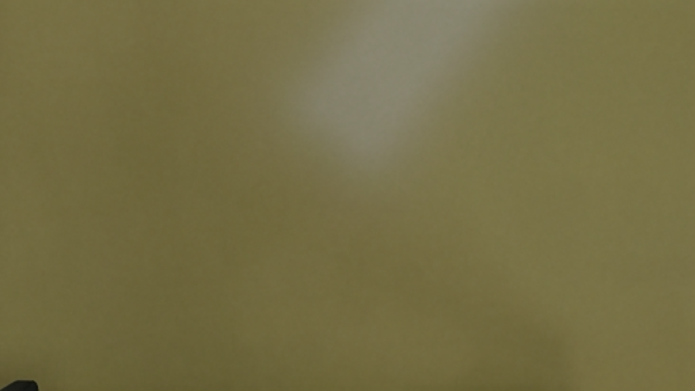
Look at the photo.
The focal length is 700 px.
<question>Moving forward 40 mm along where it's aimed, does the hand stay short of pixel (270, 166)?</question>
<answer>no</answer>
<question>Does pixel (640, 255) lie left or right of the jaws?</question>
<answer>right</answer>
<question>Fingertips: closer than 100 mm to pixel (3, 23)?</question>
<answer>yes</answer>
<question>Measured only along the gripper's pointing direction, how far away from the fingertips is pixel (640, 255)? I need it in millimetres.</question>
<answer>16 mm</answer>
<question>In the gripper frame, how far must I translate up or down so I'm aligned with pixel (270, 166)? I need it in millimetres.</question>
<answer>35 mm up</answer>
<question>How should I move, left or right, to get my gripper in line with pixel (270, 166)?</question>
<answer>left</answer>
